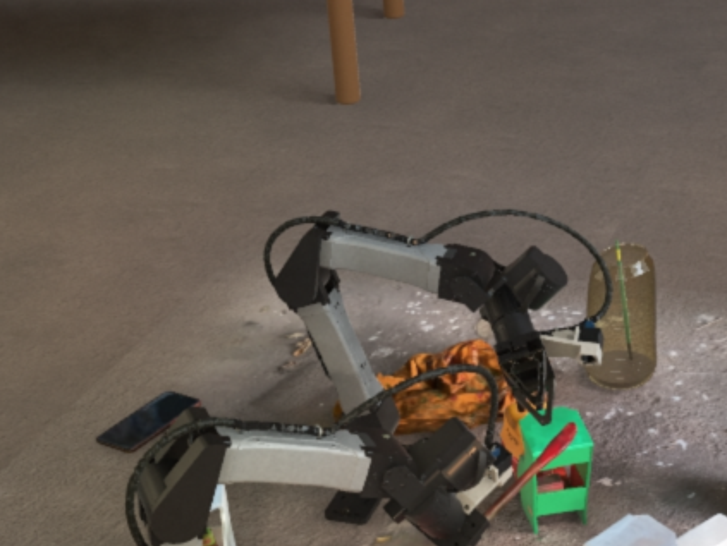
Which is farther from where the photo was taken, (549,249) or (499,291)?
(549,249)

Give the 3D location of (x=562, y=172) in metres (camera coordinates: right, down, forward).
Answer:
(0.478, -0.241, 3.393)

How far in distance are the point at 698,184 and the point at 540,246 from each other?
48.6 cm

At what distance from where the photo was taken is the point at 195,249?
3153 millimetres

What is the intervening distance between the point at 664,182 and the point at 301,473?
6.249 feet

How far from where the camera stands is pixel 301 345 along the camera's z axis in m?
2.69

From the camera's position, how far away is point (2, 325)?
2886 millimetres

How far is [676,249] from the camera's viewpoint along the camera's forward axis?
115.96 inches

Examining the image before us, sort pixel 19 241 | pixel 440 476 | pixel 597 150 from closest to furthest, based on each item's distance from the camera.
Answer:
pixel 440 476
pixel 19 241
pixel 597 150

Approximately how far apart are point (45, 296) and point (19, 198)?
2.006ft

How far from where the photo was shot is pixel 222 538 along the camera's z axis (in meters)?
2.05

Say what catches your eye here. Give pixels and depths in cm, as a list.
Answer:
- black phone (133,433): 244.1 cm
- paint brush (566,435): 188.1 cm

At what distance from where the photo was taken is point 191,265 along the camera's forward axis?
3.08m

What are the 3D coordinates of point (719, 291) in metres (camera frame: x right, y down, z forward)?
(0.695, 0.035, 2.758)

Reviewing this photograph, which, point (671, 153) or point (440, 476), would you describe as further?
point (671, 153)

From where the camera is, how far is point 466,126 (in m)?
3.75

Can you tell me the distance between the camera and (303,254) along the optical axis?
2.04 metres

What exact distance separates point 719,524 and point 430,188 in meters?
1.61
